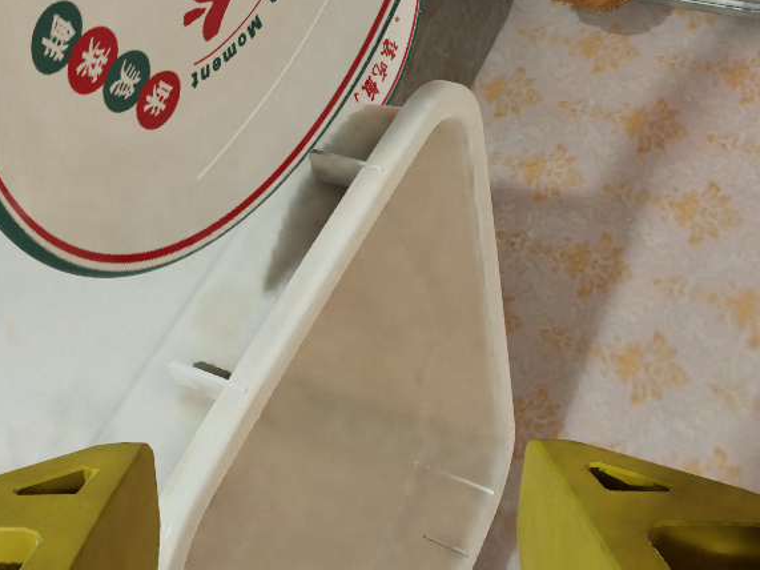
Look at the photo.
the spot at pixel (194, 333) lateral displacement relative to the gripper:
Left 1.7 inches
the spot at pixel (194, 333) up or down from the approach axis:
Down
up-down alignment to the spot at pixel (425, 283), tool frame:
Down 7.4 inches
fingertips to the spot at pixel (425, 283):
15.0 inches
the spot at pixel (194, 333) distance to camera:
12.7 inches
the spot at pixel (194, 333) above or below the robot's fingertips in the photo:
Above
